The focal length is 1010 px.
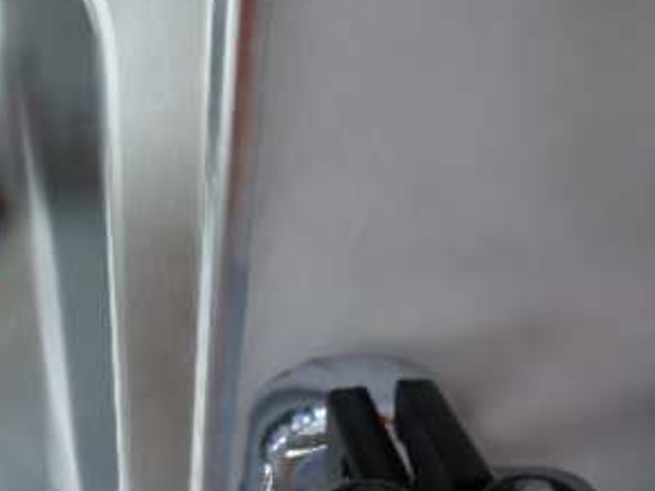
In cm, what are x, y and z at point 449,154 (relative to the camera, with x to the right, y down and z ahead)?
(2.3, -1.8, 21.3)

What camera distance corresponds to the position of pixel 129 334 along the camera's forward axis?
9.48 inches

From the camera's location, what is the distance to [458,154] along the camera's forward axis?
0.21 meters

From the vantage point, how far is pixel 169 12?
182 millimetres

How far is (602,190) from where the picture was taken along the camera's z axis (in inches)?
8.80

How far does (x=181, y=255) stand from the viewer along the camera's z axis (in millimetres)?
223

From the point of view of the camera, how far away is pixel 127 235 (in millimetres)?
218

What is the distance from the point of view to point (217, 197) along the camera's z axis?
0.21 metres

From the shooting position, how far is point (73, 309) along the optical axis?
37.1 centimetres

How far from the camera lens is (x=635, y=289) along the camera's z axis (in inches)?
9.68

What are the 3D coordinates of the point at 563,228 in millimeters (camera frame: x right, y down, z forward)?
(49, -3, 230)
